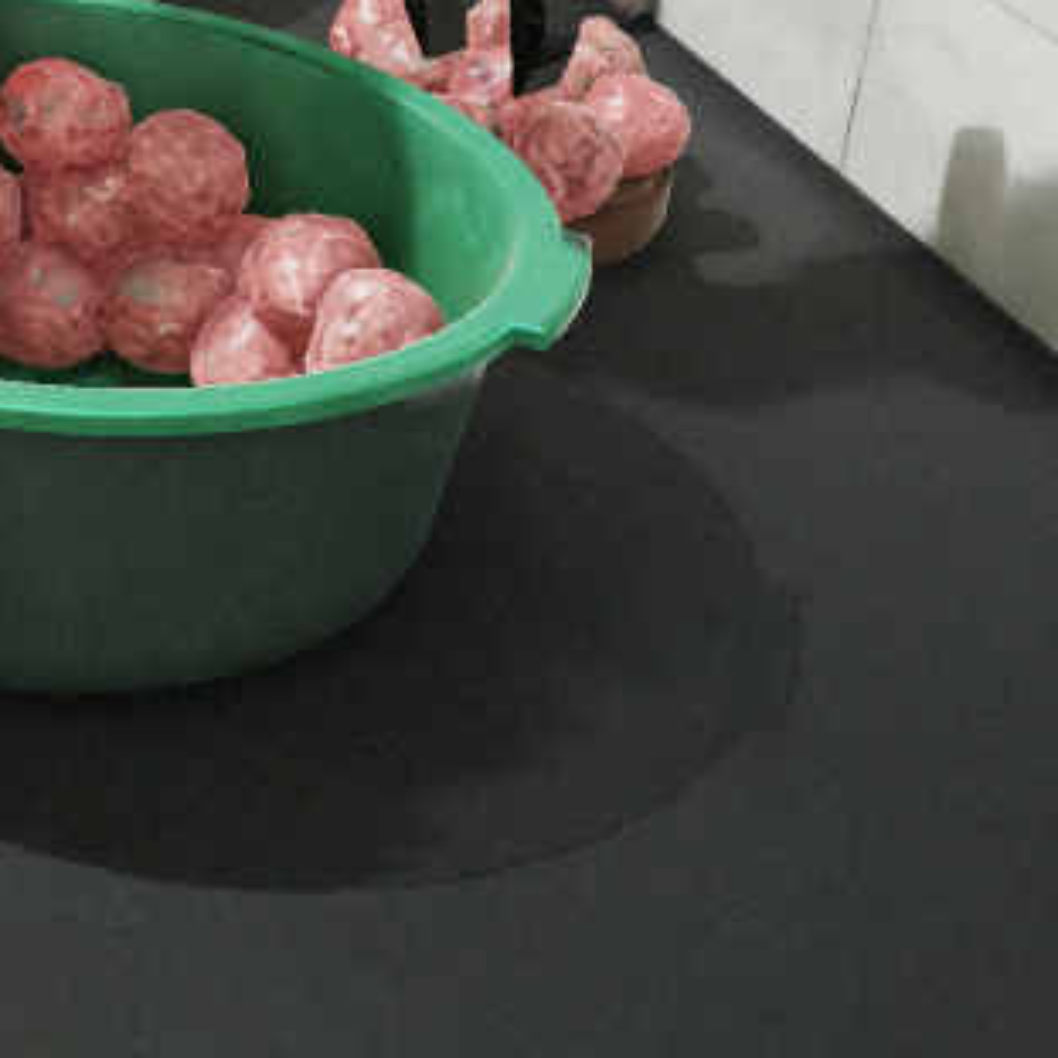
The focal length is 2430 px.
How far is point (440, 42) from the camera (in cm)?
130.8
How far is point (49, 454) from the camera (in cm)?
90.1
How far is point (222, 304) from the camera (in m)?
1.206
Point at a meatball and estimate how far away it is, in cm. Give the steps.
Position in the image: (42, 134)
Edges: (0, 92), (115, 150)
Apparent size = √((115 - 0)² + (150 - 92)²) = 129 px
True size ≈ 6.3 cm
Depth = focal length × true size / apparent size = 2430 × 6.3 / 129 = 118.7 cm
